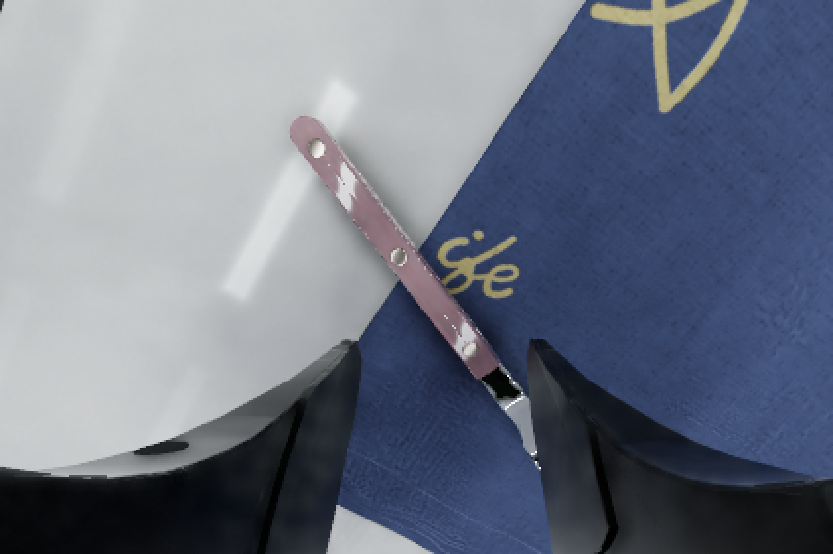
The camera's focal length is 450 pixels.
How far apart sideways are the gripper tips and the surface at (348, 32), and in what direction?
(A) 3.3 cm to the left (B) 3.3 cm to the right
(A) 3.3 cm to the left
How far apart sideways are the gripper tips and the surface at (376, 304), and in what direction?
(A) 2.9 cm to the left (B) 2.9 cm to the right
(A) 2.9 cm to the left
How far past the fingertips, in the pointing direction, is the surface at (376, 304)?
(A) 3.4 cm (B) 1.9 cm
(A) 3.4 cm
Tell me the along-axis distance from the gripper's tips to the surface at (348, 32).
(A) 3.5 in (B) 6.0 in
(A) 3.5 in
